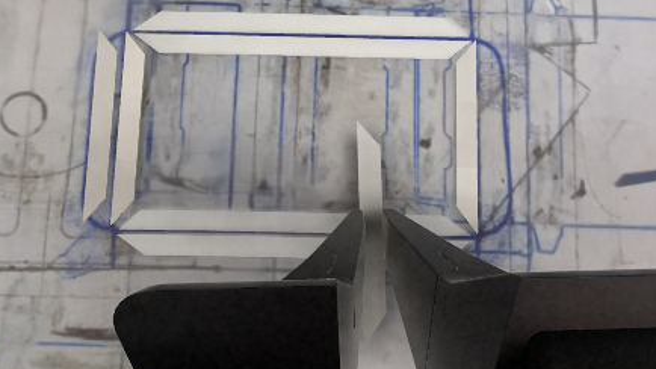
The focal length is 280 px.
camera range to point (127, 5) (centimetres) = 14.3
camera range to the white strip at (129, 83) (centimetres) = 13.8
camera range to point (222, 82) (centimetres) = 13.6
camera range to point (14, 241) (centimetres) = 13.6
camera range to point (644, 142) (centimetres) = 11.8
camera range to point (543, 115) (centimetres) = 12.3
